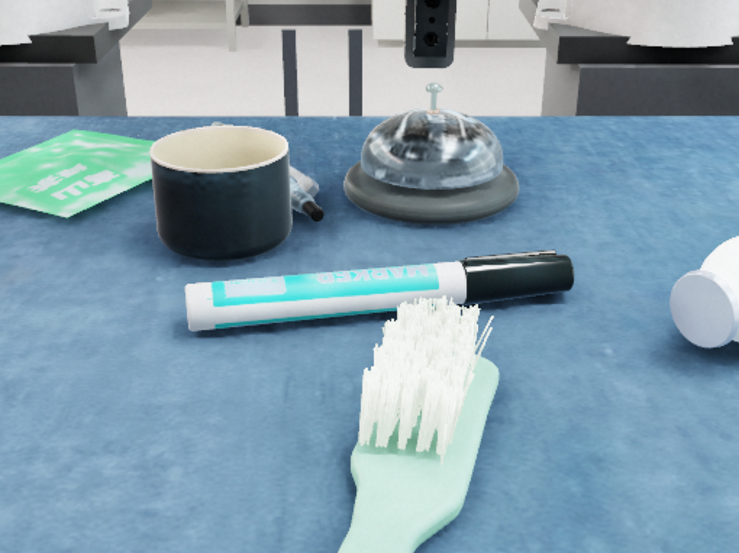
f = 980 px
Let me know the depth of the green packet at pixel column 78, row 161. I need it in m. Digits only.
0.491
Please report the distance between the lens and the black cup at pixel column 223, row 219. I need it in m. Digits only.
0.391
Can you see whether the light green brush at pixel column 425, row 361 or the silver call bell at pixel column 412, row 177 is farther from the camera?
silver call bell
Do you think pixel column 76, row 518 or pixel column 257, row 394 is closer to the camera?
pixel column 76, row 518
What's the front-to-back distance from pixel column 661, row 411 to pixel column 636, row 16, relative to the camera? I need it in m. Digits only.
0.388
